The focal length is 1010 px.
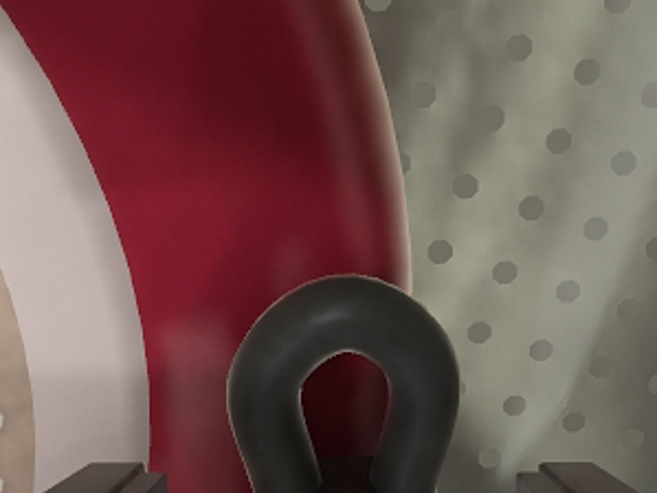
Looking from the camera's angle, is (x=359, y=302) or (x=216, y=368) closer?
(x=359, y=302)

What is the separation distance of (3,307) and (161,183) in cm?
2.5

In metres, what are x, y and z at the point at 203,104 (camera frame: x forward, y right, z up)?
(0.121, -0.015, 0.017)

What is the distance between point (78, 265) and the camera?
12.5 centimetres

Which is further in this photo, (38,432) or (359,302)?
(38,432)

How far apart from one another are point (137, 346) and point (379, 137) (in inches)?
1.62

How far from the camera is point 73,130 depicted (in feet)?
0.39

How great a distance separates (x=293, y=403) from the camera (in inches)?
4.49

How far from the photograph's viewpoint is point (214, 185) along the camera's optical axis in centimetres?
12.5

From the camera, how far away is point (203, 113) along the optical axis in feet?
0.40

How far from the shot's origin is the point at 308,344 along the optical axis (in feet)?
0.35

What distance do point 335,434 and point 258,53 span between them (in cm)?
5.4

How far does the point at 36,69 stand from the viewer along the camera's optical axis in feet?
0.38

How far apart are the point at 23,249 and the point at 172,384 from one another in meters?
0.03

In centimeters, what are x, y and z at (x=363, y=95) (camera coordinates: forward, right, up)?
(12.8, 0.4, 1.9)

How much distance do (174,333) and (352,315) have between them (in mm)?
32

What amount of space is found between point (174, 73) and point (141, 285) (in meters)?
0.03

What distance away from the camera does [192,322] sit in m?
0.13

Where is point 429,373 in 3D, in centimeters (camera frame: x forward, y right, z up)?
(11.1, 1.1, -1.4)

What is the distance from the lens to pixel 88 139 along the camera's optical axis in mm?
120
